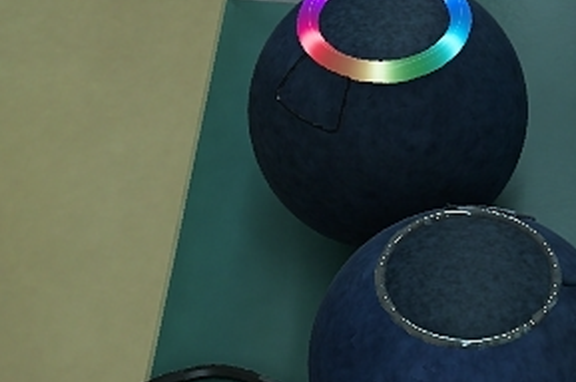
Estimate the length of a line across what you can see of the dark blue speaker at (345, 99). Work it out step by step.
Real size ≈ 12.6 cm
Opposite edges: (247, 107), (525, 87)
Size in the image = sqrt((525 - 247)^2 + (107 - 87)^2) = 279 px
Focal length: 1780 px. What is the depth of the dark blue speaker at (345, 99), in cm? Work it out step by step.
Depth = focal length * real size / size in the image = 1780 * 12.6 / 279 = 80.4 cm
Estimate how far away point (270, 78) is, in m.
0.80
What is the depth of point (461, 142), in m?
0.78
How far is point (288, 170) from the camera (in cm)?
80.1
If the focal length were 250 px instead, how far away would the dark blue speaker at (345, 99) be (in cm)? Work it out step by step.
Depth = focal length * real size / size in the image = 250 * 12.6 / 279 = 11.3 cm
